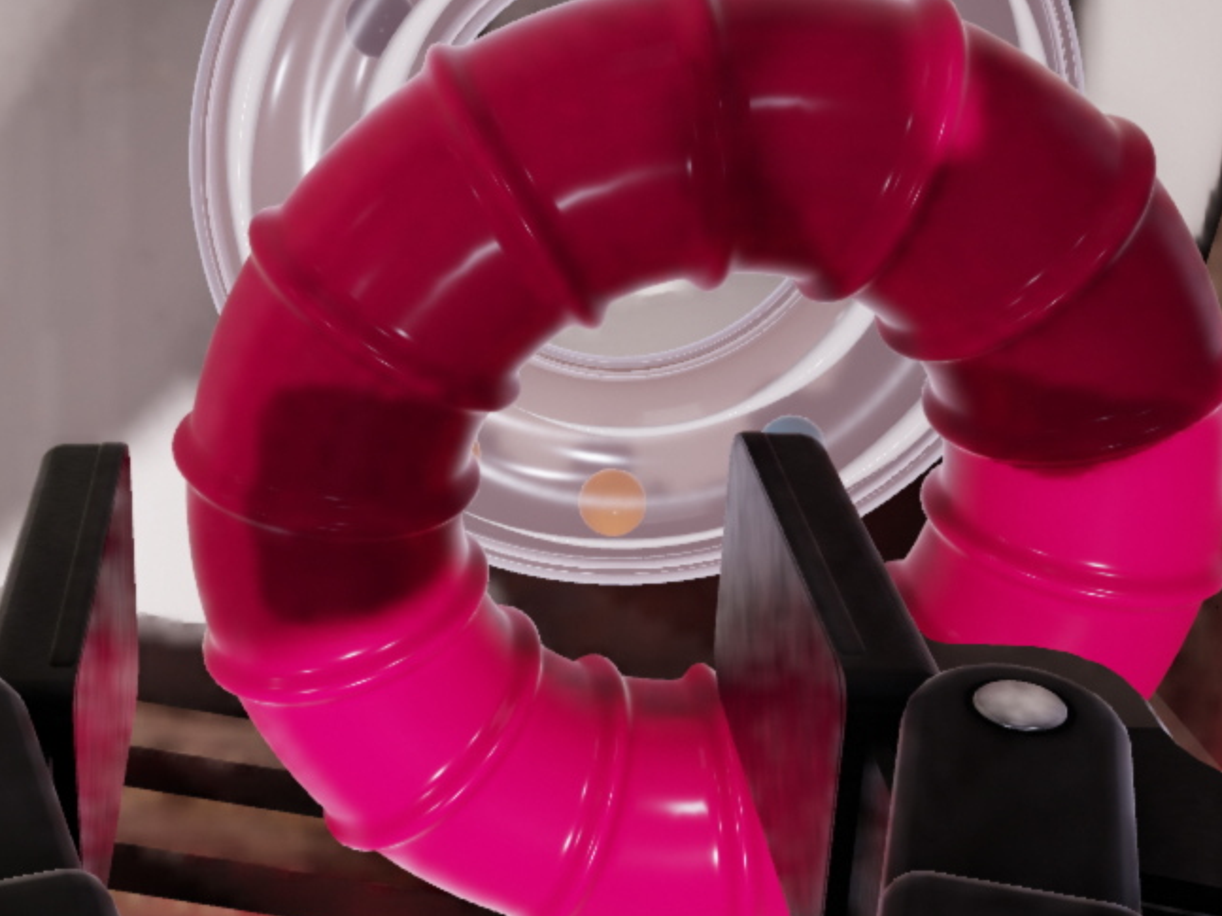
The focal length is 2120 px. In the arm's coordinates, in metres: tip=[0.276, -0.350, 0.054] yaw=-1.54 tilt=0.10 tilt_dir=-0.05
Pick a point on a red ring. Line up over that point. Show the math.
Red ring: at (992, 240)
Where the gripper would land: (418, 473)
Gap right in the image ≈ 0.046 m
Gap up in the image ≈ 0.021 m
Image right, in the arm's axes = (cos(yaw), sin(yaw)) = (cos(-1.54), sin(-1.54)) = (0.031, -1.000)
Image up, in the arm's axes = (-sin(yaw), cos(yaw)) = (1.000, 0.031)
Move = gap right · image right + gap up · image up = 0.046 · (0.031, -1.000) + 0.021 · (1.000, 0.031) = (0.022, -0.045) m
Goal = tip + move = (0.276, -0.350) + (0.022, -0.045) = (0.298, -0.395) m
Distance to move = √(0.022² + (-0.045)²) = 0.050 m
Lined up already (within 0.02 m)? 0.050 ≥ 0.02, so no
